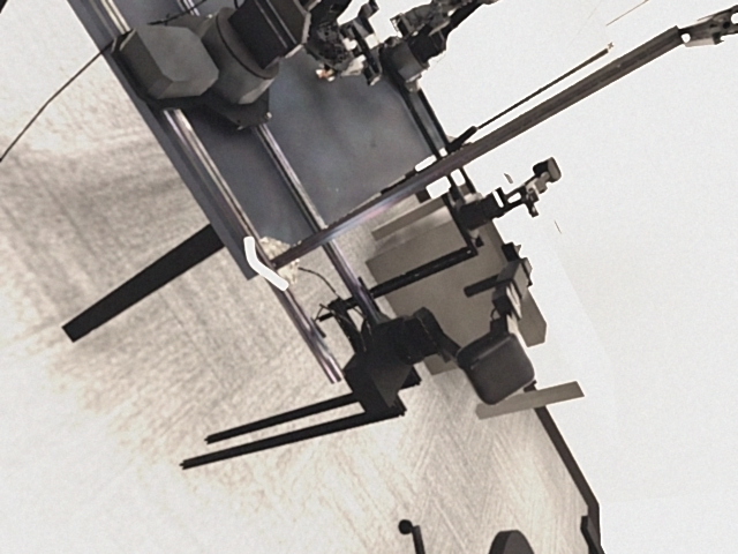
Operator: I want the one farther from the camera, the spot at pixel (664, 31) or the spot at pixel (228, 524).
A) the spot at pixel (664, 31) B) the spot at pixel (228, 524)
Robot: B)
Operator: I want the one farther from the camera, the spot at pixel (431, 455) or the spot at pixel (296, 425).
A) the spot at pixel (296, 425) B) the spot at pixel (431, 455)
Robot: B)
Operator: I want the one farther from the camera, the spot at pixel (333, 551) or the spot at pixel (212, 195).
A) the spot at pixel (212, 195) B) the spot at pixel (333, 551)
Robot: B)
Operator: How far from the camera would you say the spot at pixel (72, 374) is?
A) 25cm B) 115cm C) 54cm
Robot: B)
